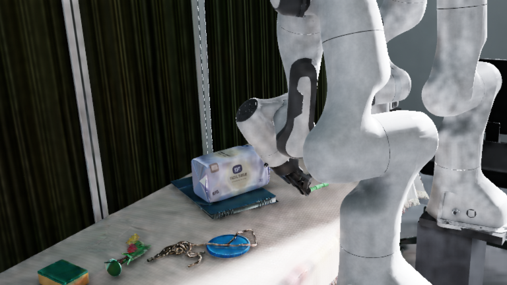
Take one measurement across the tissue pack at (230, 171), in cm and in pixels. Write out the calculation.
Real span: about 14.0 cm
Edge pixels: (224, 149), (237, 195)
Span in pixels = sqrt((237 - 224)^2 + (195 - 149)^2) = 48 px
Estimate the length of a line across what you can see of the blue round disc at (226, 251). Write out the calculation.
Real span: about 9.4 cm
Edge pixels: (207, 251), (246, 251)
Span in pixels = 246 - 207 = 39 px
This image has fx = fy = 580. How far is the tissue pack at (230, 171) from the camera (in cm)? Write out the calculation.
Distance from the camera = focal length * real span / span in pixels = 580 * 14.0 / 48 = 169.2 cm
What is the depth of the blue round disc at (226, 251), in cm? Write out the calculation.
Distance from the camera = focal length * real span / span in pixels = 580 * 9.4 / 39 = 139.8 cm
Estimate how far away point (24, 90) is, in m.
1.593
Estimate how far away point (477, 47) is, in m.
1.320
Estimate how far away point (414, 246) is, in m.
2.879
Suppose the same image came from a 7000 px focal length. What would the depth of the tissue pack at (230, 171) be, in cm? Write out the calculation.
Distance from the camera = focal length * real span / span in pixels = 7000 * 14.0 / 48 = 2041.7 cm
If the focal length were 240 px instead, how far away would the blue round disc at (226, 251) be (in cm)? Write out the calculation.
Distance from the camera = focal length * real span / span in pixels = 240 * 9.4 / 39 = 57.8 cm
